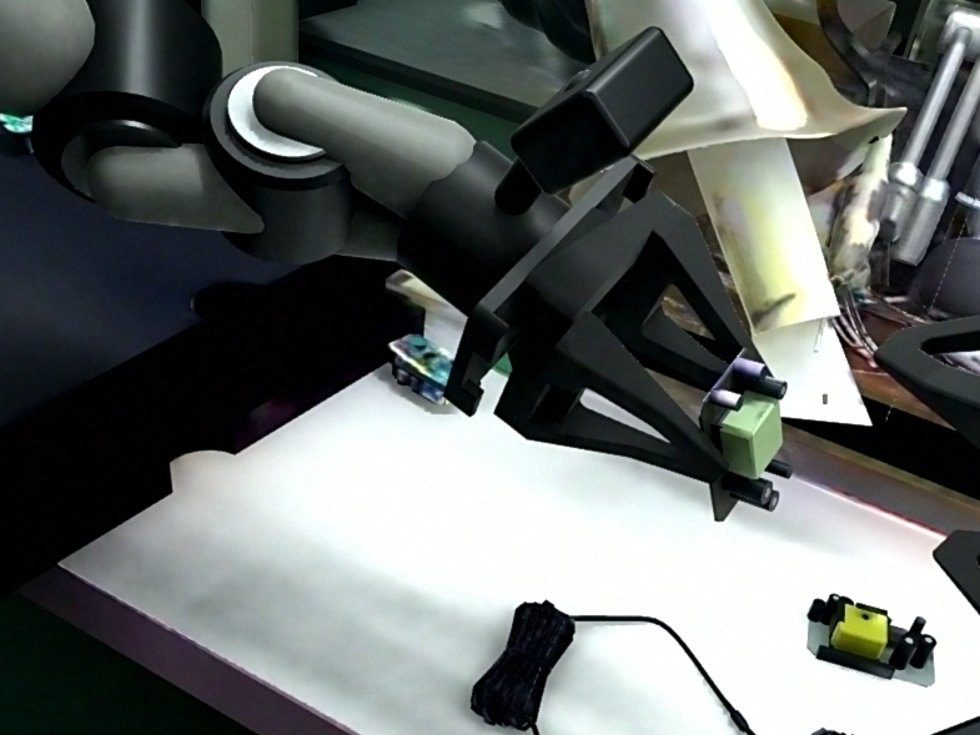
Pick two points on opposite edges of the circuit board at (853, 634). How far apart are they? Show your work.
Physical span ≈ 6.3 cm
Edge pixels: (809, 622), (933, 656)
Span in the image = sqrt((933 - 809)^2 + (656 - 622)^2) = 129 px
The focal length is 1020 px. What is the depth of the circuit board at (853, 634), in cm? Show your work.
Distance from the camera = focal length * physical span / span in the image = 1020 * 6.3 / 129 = 49.8 cm
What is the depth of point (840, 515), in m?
0.616
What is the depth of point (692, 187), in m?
0.557
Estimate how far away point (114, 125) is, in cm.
34.5
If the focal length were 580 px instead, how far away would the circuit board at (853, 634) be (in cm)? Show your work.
Distance from the camera = focal length * physical span / span in the image = 580 * 6.3 / 129 = 28.3 cm
